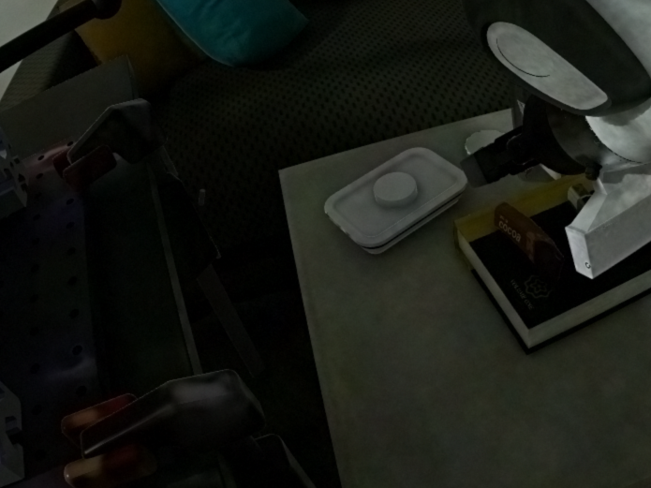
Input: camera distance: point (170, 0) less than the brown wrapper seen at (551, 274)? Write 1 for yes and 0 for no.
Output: 0
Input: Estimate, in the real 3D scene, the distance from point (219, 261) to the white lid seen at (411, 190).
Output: 21.6 inches
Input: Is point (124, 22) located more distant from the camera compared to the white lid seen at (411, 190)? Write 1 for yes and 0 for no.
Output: 1
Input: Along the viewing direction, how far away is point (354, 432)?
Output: 21.2 inches
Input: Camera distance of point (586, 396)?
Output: 19.8 inches
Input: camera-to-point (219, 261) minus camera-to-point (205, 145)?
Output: 7.2 inches
